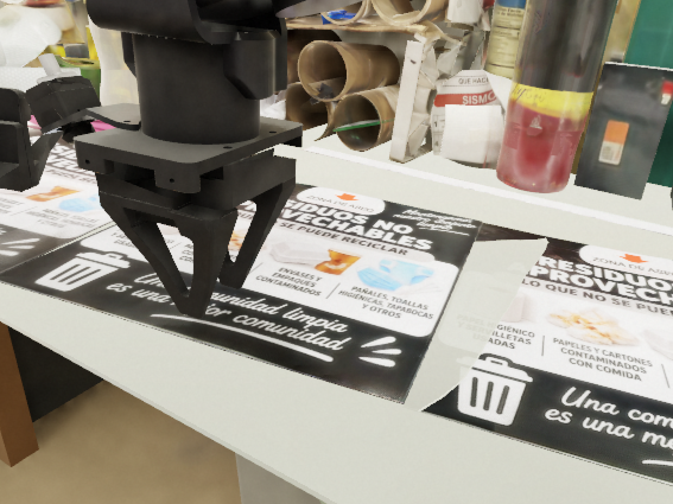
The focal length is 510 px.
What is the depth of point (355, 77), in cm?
73.7
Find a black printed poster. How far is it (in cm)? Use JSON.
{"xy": [617, 380], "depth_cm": 32.4}
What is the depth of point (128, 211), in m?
0.25
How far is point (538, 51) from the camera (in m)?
0.60
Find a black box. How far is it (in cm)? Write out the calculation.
Pixel: (620, 134)
Edges: (611, 193), (643, 65)
Span in the image = √((643 - 611)² + (193 - 65)²) = 132 px
Actual span ≈ 16.4 cm
Distance from the camera = focal length · actual span / span in the image = 510 · 16.4 / 132 = 63.4 cm
